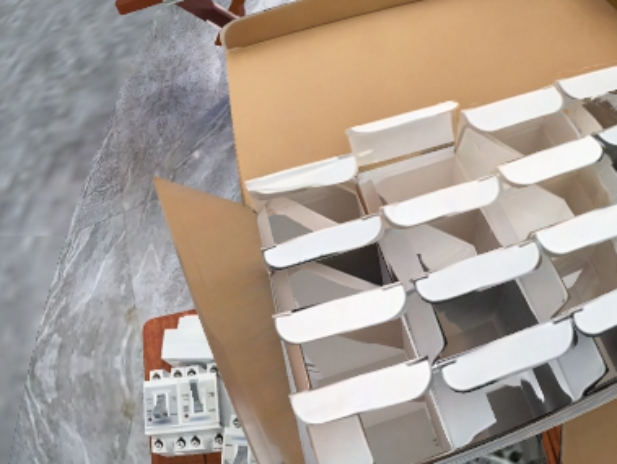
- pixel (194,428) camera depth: 0.379 metres.
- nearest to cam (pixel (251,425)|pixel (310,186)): Pixel (251,425).
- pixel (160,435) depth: 0.391 metres.
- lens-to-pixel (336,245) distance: 0.222 metres.
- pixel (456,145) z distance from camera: 0.266 metres.
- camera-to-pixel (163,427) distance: 0.383 metres.
